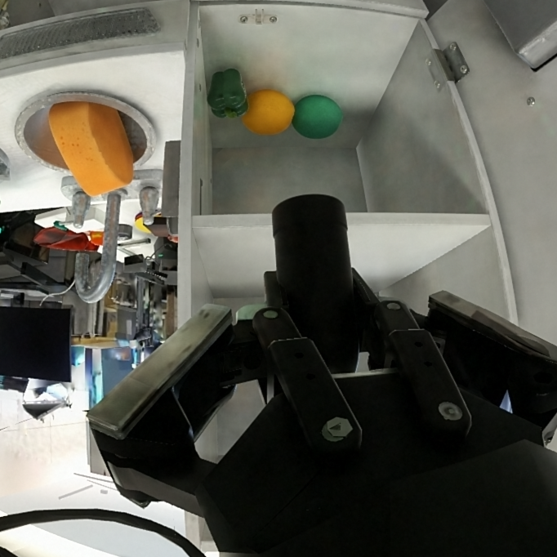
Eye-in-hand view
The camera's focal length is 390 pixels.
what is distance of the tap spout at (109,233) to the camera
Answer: About 45.8 cm.
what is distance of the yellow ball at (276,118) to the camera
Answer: About 43.5 cm.
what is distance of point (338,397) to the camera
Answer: About 8.2 cm.
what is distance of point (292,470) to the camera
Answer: About 7.1 cm.
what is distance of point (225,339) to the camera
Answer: About 11.3 cm.
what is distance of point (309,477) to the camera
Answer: About 6.8 cm.
